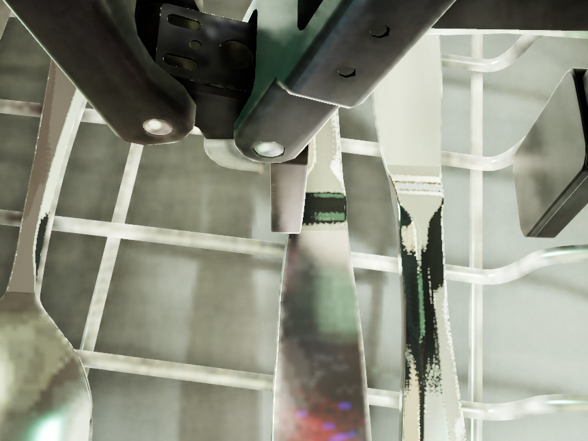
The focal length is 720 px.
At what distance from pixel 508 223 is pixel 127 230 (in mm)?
112

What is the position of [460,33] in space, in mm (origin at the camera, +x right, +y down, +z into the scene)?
(23, -25, 97)

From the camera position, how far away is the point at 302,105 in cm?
10.7

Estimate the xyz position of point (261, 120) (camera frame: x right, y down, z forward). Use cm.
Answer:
(-0.5, -1.6, 11.1)

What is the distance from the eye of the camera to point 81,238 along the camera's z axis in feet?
0.654

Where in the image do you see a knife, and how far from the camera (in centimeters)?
[421,190], 17.0 centimeters

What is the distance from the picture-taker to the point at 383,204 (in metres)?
0.211

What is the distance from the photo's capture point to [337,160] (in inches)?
6.80

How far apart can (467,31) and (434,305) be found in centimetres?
7.6

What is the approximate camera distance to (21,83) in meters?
0.218

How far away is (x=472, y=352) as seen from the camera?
6.42 inches

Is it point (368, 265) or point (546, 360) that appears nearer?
point (368, 265)

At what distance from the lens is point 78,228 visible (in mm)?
166

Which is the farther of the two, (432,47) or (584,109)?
(432,47)

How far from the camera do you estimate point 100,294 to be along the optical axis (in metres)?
0.163

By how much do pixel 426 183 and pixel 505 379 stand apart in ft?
0.199

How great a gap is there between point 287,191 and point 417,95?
61 millimetres

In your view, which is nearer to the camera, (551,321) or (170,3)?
(170,3)
